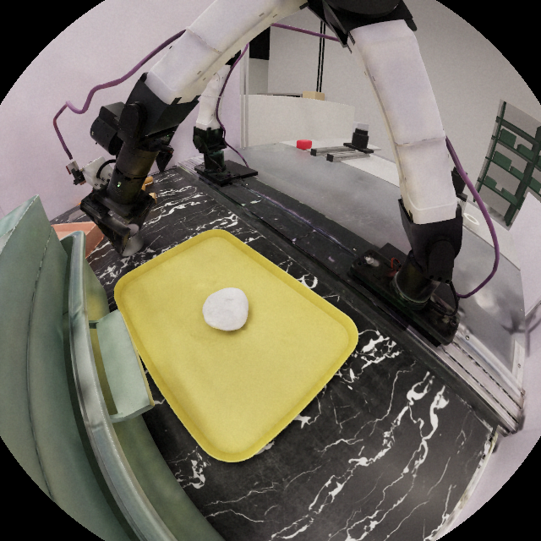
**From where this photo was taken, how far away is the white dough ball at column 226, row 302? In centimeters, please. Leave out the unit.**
25.7

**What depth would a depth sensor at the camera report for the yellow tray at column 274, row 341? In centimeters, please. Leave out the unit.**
24.5

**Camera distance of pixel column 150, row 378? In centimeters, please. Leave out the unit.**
20.4

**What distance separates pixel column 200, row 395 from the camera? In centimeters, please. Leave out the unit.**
19.5

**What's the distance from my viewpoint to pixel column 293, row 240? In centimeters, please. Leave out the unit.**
39.4

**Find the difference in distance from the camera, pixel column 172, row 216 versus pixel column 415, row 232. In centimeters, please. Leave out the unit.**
25.4

